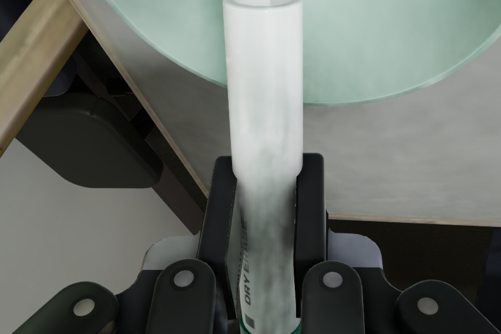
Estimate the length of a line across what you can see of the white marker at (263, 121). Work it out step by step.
Actual size ≈ 1.8 cm
Edges: (229, 121), (302, 121)
Size in the image = 302 - 229 = 73 px
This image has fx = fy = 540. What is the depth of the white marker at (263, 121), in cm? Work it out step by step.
Distance from the camera = focal length × actual size / size in the image = 540 × 1.8 / 73 = 13.3 cm
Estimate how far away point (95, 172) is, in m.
1.261
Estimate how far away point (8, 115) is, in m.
0.389
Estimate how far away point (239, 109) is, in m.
0.127
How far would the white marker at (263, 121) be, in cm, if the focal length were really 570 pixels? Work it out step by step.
Distance from the camera = focal length × actual size / size in the image = 570 × 1.8 / 73 = 14.1 cm
